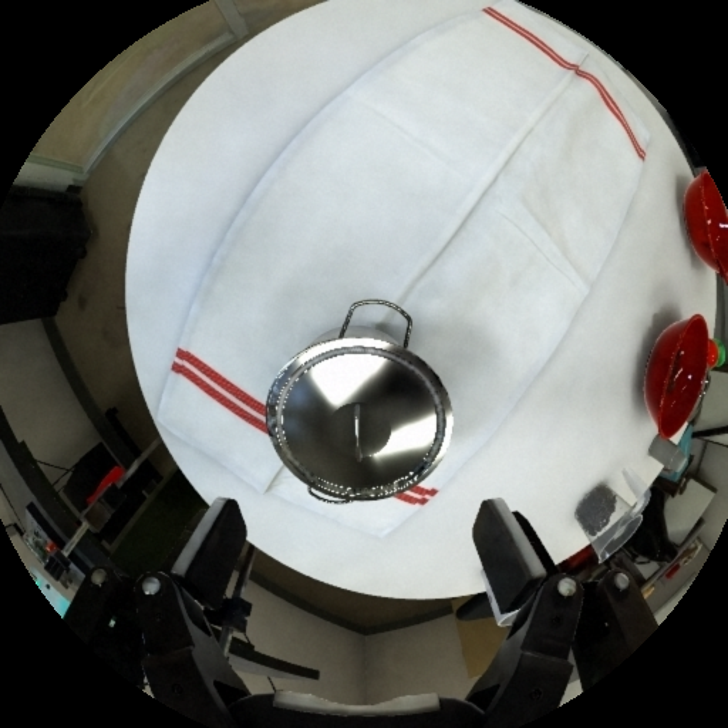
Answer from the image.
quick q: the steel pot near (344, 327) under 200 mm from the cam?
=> yes
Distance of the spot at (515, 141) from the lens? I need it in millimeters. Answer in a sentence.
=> Along the camera's viewing axis, the spot at (515, 141) is 141 mm out.
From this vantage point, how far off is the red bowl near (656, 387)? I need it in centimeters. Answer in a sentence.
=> The distance between the lens and the red bowl near (656, 387) is 17.6 cm.
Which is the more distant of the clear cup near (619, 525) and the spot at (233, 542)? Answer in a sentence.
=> Comparing how far the clear cup near (619, 525) and the spot at (233, 542) are from the camera, the farther is the clear cup near (619, 525).
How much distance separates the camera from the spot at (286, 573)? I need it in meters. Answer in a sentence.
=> The distance from the camera to the spot at (286, 573) is 1.391 m.
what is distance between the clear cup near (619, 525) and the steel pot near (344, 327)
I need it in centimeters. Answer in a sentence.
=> Going straight from the clear cup near (619, 525) to the steel pot near (344, 327) covers 39.5 cm.
